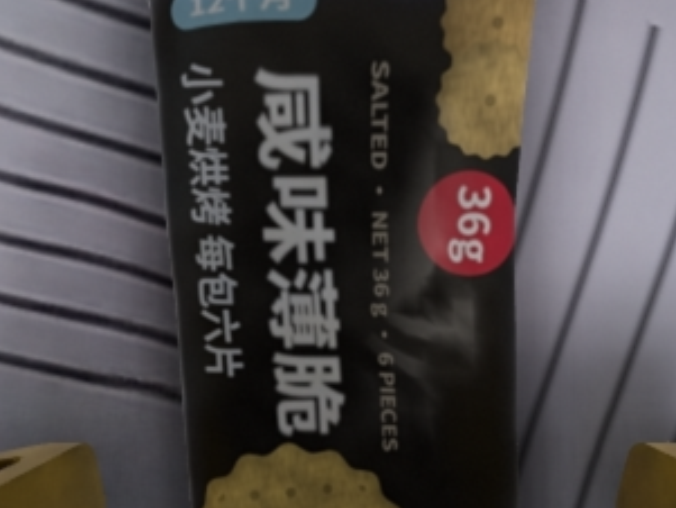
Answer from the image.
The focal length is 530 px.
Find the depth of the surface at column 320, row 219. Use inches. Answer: ~3.0in.
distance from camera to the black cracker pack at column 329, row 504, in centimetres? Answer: ~7.6cm.
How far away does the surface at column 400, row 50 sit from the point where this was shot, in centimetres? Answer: ~7.5cm.
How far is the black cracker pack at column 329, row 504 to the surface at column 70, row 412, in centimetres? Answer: ~5.0cm.
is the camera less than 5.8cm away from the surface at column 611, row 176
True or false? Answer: False.
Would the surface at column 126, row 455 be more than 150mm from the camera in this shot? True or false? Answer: False.
